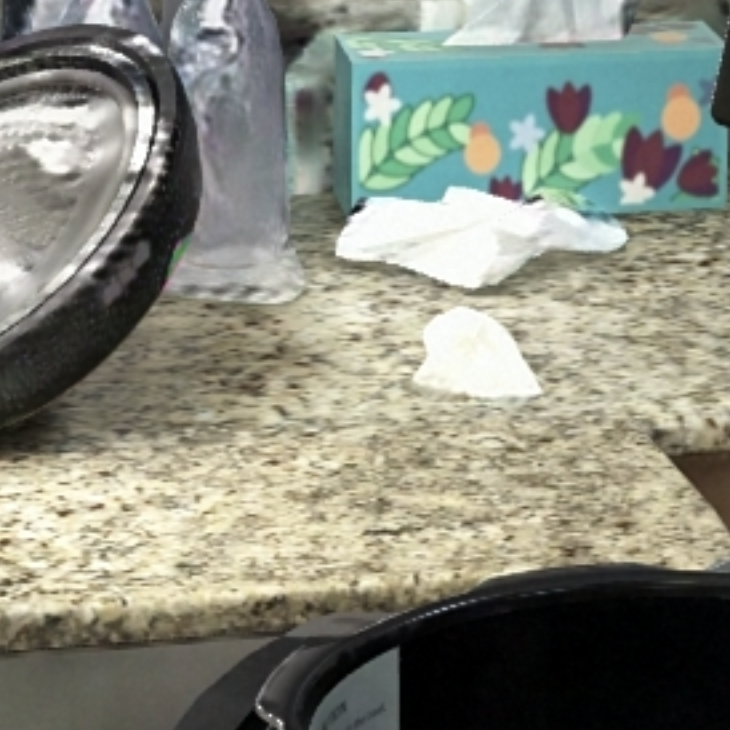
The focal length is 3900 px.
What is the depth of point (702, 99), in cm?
222.6
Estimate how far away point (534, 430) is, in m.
1.848
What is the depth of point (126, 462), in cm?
179.1
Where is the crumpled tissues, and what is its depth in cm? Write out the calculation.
Pixel: (563, 219)
Edges: (341, 233), (625, 241)
Span in the image = √((625 − 341)² + (241 − 233)²) = 284 px
True span ≈ 16.0 cm
Distance from the camera = focal length × true span ÷ span in the image = 3900 × 16.0 ÷ 284 = 219.7 cm
